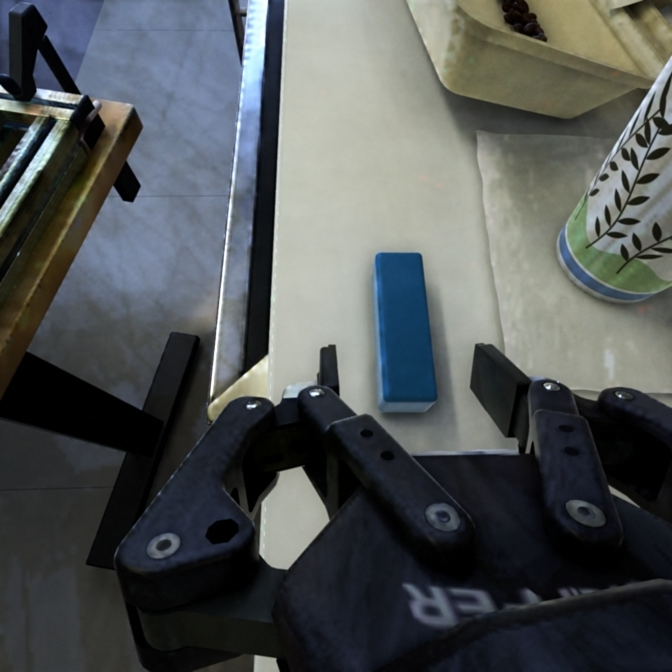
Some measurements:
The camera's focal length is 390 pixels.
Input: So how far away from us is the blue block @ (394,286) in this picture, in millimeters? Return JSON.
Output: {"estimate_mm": 191}
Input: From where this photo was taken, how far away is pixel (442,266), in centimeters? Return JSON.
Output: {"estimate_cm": 22}
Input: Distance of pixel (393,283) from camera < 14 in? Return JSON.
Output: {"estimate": true}
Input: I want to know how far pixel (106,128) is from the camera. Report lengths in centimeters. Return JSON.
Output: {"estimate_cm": 45}
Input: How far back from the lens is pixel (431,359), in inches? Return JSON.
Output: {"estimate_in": 7}
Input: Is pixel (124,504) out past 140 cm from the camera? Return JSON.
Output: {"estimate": false}
